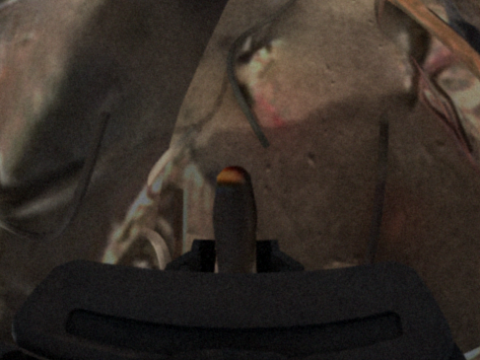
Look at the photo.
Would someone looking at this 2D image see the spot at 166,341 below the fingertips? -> Yes.
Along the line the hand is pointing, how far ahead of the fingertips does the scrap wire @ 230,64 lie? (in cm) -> 9.7 cm.
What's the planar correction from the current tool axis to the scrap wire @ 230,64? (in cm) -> 0.6 cm to the left, then 13.0 cm up.
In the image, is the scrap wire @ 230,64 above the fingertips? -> Yes.
